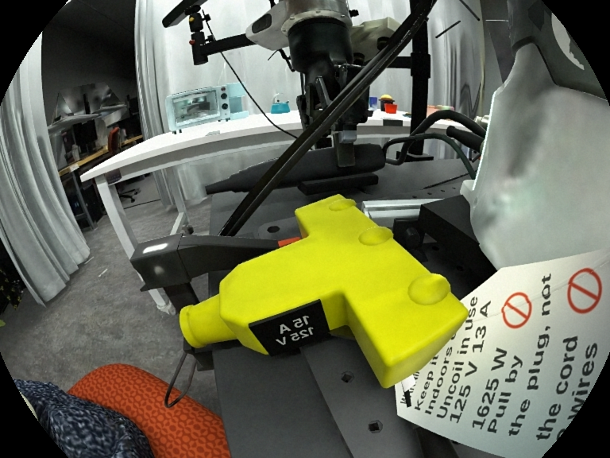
Determine whether the yellow power strip at (334, 264) is positioned at a distance of less than 2 in from the camera. Answer yes or no.
Answer:
No.
Say the depth of the spot at (469, 219). [inches]
Answer:
Around 4.2 in.
How far does the camera sit from the spot at (371, 175), in inches?
Answer:
Approximately 10.1 in.
What's the as-the-crow-flies distance from the spot at (327, 314) to the spot at (371, 175), in inches?
Answer:
Looks like 8.2 in.
dist the spot at (420, 100) to the yellow power strip at (334, 264), in inches?
Answer:
The distance is about 16.9 in.
